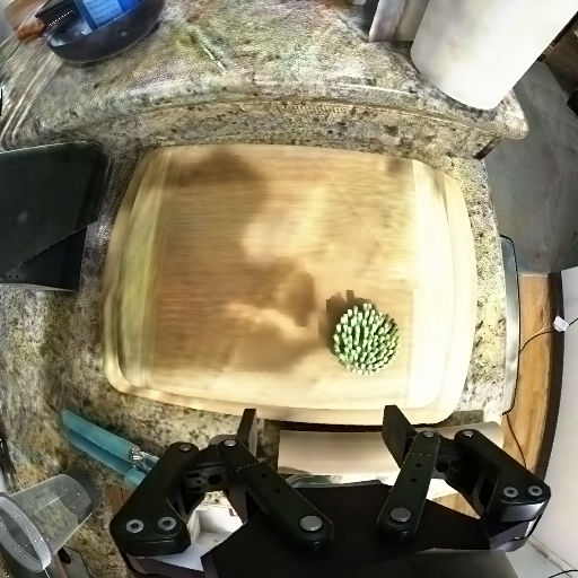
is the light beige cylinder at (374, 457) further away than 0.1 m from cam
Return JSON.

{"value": true}

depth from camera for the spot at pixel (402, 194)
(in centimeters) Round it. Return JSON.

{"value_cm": 30}

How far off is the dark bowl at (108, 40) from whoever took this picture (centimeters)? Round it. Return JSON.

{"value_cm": 20}

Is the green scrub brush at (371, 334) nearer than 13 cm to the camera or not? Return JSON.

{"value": false}

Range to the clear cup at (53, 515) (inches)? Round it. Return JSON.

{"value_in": 7}

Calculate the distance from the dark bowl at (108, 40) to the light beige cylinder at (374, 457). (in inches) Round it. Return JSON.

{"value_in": 21}

